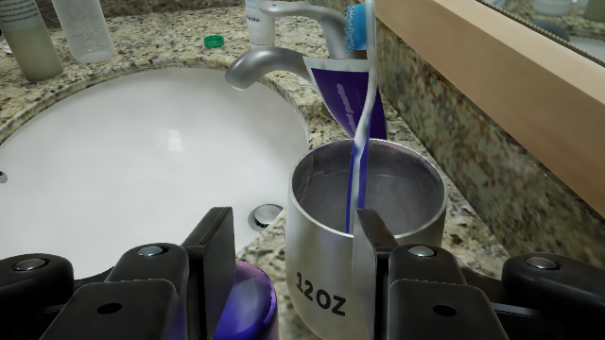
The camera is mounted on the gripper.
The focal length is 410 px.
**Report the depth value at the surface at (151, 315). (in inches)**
1.7 inches

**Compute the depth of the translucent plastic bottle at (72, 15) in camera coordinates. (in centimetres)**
55.1 centimetres

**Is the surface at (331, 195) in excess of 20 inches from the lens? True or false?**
false

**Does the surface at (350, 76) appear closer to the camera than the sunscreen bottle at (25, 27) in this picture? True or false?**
true

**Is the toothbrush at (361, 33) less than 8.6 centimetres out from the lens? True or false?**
false

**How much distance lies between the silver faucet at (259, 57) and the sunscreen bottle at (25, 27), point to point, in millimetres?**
333 millimetres

